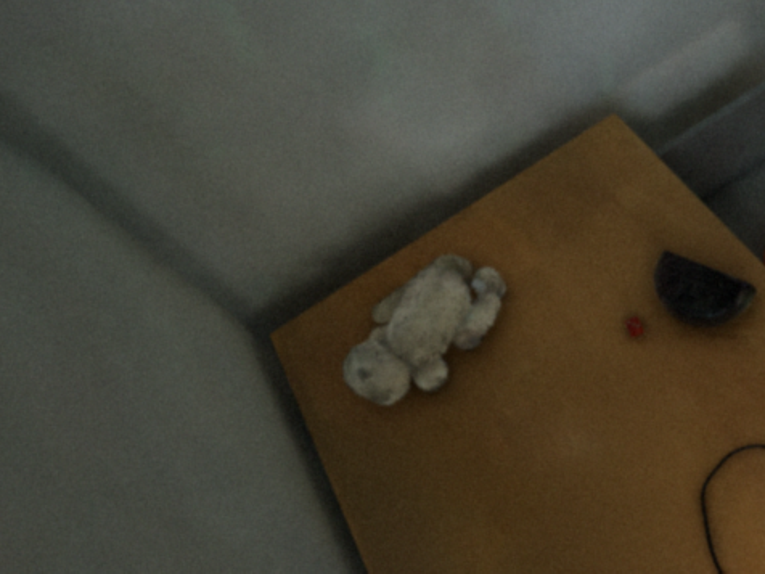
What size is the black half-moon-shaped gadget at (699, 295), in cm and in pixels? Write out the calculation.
Physical size ≈ 9.0 cm
Edges: (654, 277), (742, 313)
Size in pixels = √((742 - 654)² + (313 - 277)²) = 95 px
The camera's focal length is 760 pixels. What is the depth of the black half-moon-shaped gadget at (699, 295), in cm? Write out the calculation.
Distance from the camera = focal length · physical size / size in pixels = 760 · 9.0 / 95 = 72.0 cm
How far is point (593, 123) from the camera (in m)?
1.024
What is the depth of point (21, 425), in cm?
42.4
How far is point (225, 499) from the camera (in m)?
0.600
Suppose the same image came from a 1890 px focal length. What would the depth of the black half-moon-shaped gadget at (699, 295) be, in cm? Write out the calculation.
Distance from the camera = focal length · physical size / size in pixels = 1890 · 9.0 / 95 = 179.1 cm
